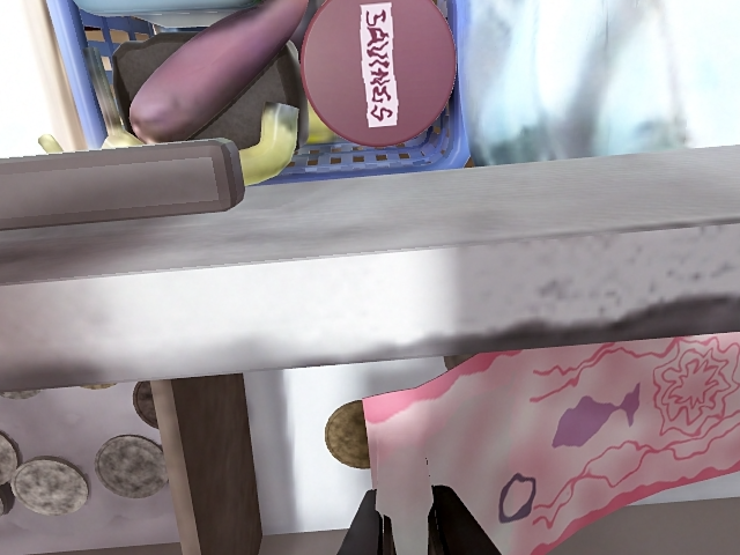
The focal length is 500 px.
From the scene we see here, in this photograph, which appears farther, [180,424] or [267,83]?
[267,83]

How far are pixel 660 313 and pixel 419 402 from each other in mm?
44

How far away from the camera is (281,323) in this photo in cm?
8.5

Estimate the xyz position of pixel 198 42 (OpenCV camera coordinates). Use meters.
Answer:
(-0.100, -0.137, 0.293)

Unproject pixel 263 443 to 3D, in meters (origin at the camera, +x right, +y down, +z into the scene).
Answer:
(-0.034, 0.053, 0.160)

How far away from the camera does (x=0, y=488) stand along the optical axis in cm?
16.4

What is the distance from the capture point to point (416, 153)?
15.03 inches

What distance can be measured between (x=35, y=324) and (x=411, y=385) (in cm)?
10.2

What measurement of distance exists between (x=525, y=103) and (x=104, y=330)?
22.0 centimetres

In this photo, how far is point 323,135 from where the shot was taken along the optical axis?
41.4 cm

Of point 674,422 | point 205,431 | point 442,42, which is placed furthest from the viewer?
point 442,42

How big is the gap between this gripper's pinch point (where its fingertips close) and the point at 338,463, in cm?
7.7

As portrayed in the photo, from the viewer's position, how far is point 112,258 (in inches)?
3.64

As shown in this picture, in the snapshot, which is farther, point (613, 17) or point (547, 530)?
point (613, 17)

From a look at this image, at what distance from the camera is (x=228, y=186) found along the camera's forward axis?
102 millimetres

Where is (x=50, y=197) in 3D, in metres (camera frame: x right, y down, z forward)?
(-0.064, -0.016, 0.101)

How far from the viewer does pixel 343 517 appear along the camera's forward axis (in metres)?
0.171

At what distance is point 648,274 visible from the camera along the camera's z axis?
0.084 m

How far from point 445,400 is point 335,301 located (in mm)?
28

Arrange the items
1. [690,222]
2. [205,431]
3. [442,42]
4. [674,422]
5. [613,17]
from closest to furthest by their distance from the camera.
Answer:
1. [690,222]
2. [205,431]
3. [674,422]
4. [613,17]
5. [442,42]

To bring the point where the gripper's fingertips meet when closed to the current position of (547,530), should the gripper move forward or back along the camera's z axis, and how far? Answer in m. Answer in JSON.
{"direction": "forward", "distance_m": 0.038}

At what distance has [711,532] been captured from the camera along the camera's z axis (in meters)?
0.159

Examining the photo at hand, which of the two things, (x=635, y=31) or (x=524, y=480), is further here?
(x=635, y=31)

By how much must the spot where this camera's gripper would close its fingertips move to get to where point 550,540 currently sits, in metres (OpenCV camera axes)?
(0.040, 0.024, 0.039)

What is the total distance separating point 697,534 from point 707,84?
0.544 ft

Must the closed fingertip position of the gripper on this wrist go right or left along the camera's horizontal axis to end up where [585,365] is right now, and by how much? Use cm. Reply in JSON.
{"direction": "right", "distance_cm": 4.7}
